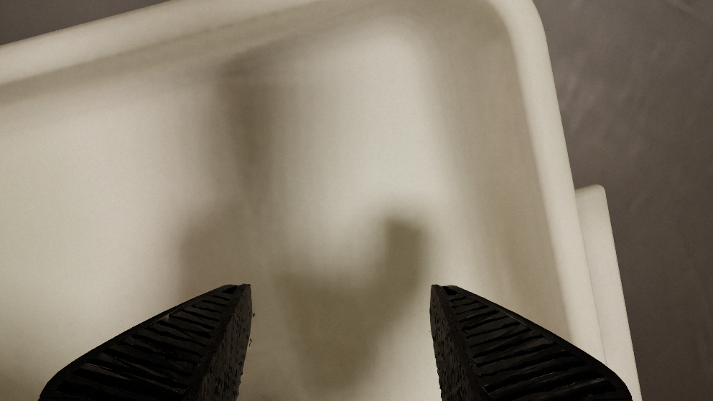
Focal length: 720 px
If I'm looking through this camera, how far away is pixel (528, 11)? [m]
Close to 0.195 meters.
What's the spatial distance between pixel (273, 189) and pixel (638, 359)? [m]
Roughly 0.169 meters.
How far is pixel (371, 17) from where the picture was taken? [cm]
Around 25.3 centimeters.
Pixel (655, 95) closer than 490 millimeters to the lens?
yes
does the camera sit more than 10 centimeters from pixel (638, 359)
yes
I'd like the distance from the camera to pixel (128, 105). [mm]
263 millimeters.
